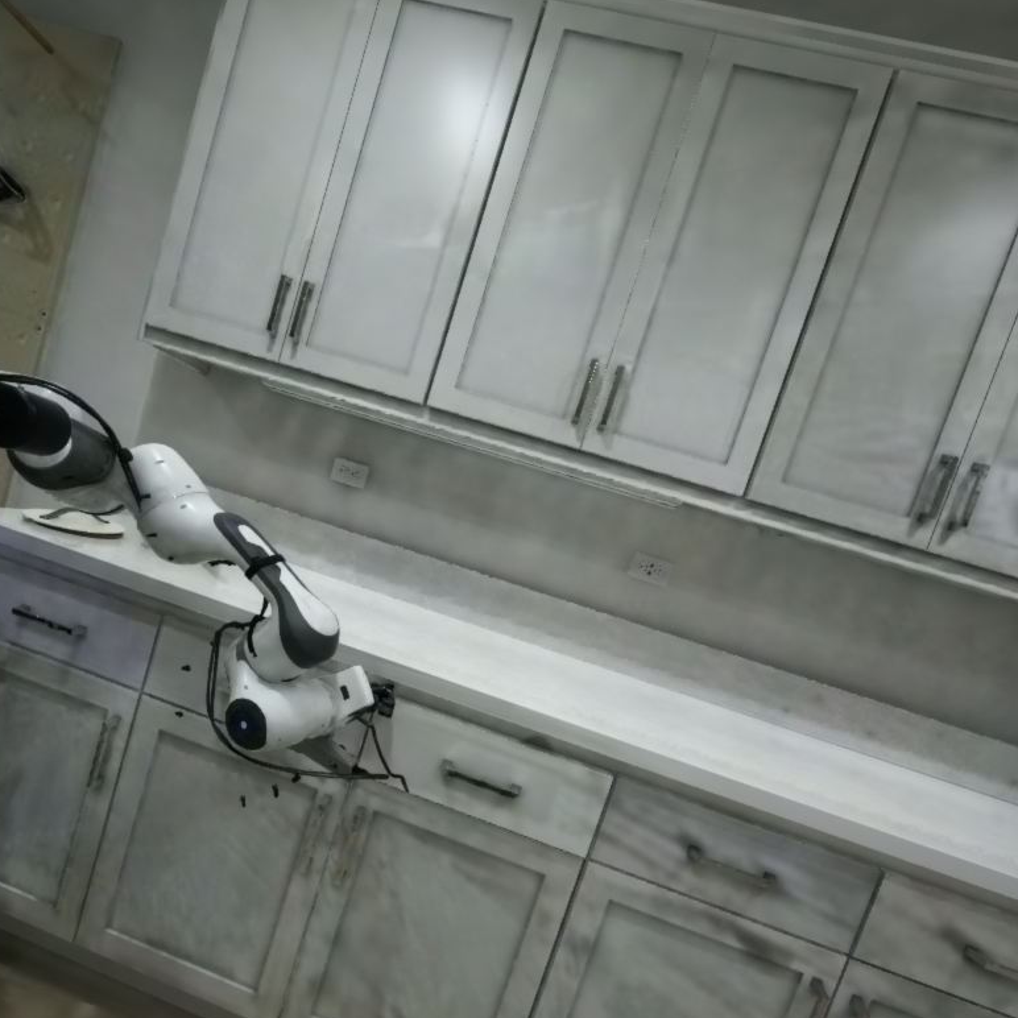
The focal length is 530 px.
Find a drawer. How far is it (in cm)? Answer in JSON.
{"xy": [439, 753], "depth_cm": 99.7}
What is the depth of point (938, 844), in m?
0.915
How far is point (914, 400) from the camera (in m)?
1.169
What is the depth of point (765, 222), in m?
1.192
